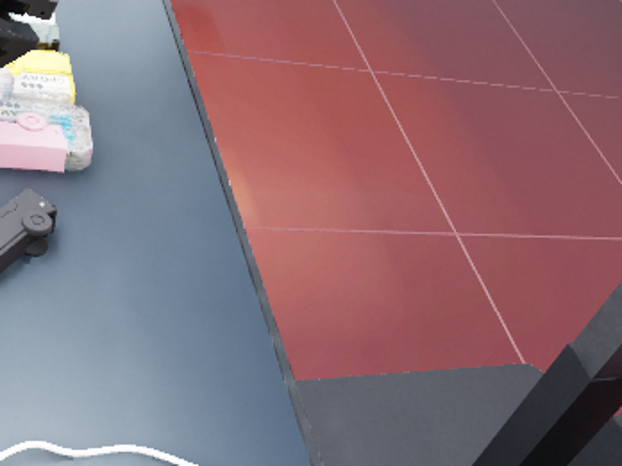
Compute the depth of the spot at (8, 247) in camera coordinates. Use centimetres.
60.4cm
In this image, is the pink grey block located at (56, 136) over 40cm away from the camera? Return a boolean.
true
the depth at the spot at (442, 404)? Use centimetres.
134.0cm
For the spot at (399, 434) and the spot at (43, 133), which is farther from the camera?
the spot at (399, 434)
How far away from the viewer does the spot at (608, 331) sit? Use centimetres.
92.4cm
